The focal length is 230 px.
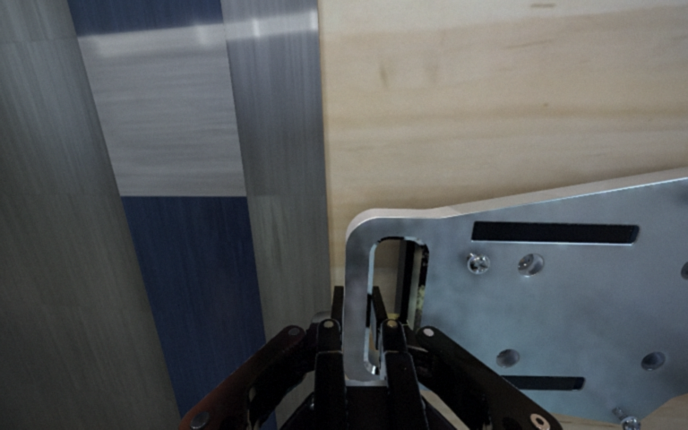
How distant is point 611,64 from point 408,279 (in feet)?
0.602

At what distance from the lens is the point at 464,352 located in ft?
0.356

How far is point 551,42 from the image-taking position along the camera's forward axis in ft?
0.472

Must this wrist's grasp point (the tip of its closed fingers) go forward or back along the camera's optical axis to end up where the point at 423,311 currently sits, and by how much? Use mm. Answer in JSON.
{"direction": "back", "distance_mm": 23}

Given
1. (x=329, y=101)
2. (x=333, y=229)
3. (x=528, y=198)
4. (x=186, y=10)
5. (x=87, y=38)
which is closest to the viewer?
(x=528, y=198)

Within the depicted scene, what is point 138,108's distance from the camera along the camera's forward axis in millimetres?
938

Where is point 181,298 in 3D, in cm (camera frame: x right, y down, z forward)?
(-81.0, 41.7, 116.5)

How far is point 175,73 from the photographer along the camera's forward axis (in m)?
0.885

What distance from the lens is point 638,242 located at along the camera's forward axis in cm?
13.7

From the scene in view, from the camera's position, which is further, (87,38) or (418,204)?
(87,38)

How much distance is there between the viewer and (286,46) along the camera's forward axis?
2.686ft

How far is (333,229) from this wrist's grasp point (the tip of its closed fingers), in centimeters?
5.6

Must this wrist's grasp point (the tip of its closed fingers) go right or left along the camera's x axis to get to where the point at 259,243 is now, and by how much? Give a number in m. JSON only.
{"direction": "left", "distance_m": 0.383}

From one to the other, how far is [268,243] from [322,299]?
0.354 m

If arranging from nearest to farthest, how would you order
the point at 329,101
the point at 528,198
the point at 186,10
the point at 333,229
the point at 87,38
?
the point at 528,198
the point at 329,101
the point at 333,229
the point at 186,10
the point at 87,38

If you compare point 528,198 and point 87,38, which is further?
point 87,38

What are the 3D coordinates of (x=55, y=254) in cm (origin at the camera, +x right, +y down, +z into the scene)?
(-146.6, 20.2, 118.7)

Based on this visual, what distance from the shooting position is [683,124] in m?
0.147

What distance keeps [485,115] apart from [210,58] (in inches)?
40.99

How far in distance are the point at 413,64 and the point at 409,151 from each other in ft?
0.183

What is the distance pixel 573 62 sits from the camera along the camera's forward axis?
0.476 ft

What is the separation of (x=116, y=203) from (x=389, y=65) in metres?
1.401

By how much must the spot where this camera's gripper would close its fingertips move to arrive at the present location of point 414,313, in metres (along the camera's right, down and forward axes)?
(0.038, 0.004, -0.017)

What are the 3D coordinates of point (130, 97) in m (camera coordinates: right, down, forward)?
(-0.849, -0.468, 0.929)

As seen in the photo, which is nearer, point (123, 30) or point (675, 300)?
point (675, 300)

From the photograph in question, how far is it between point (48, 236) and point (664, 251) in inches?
76.60

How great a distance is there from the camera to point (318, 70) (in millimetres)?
827
